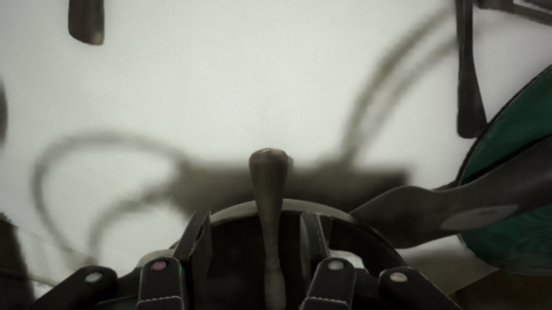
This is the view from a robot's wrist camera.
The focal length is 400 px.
[request] Which horizontal and vertical shift centers the end effector on the utensil near 262,178 (millimetres)? Reply in plain English.
[reply] Correction is 1mm right and 5mm up.
[request] What move do the gripper fingers need, in their own frame, to reach point 545,171 (millimetres)? Reply in plain English.
[reply] Move the gripper 144mm right, 14mm up and 35mm forward.
[request] Please report the distance between the fingertips and point 65,173. Answer in millimetres. Reply in plain English.
[reply] Approximately 168mm.
